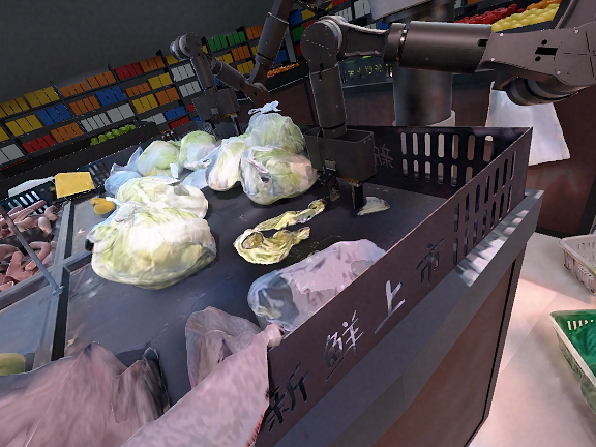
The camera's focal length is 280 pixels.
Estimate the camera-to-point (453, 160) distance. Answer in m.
0.532 m

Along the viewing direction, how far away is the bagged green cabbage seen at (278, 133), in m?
0.743 m

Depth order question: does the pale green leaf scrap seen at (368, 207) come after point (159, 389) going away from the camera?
yep

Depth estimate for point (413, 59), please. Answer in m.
0.411 m

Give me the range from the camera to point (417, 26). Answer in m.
0.396 m

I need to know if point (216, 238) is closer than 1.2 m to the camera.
yep

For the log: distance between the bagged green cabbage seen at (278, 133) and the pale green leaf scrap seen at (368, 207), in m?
0.318 m

